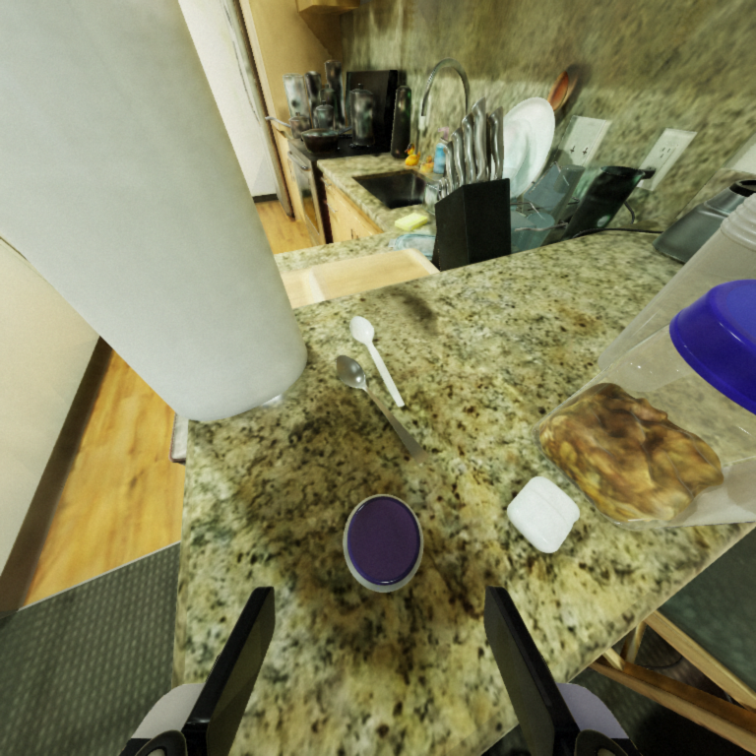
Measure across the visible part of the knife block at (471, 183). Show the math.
Real size ≈ 16.6 cm
Endpoints: (438, 184), (509, 183)
Size in the image = sqrt((509 - 438)^2 + (184 - 183)^2) = 71 px
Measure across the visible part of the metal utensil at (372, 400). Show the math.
Real size ≈ 17.2 cm
Endpoints: (337, 356), (422, 462)
Size in the image = sqrt((422 - 337)^2 + (462 - 356)^2) = 136 px
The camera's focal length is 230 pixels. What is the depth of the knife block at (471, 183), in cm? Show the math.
Distance from the camera = focal length * real size / size in the image = 230 * 16.6 / 71 = 53.8 cm
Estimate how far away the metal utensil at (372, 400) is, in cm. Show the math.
Distance from the camera = focal length * real size / size in the image = 230 * 17.2 / 136 = 29.1 cm
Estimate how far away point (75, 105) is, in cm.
10.3
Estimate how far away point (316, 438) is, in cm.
26.8
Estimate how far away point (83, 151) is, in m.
0.111
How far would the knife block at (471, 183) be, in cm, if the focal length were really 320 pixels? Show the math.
Distance from the camera = focal length * real size / size in the image = 320 * 16.6 / 71 = 74.8 cm
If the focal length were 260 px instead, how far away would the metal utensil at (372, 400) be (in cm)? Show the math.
Distance from the camera = focal length * real size / size in the image = 260 * 17.2 / 136 = 32.9 cm
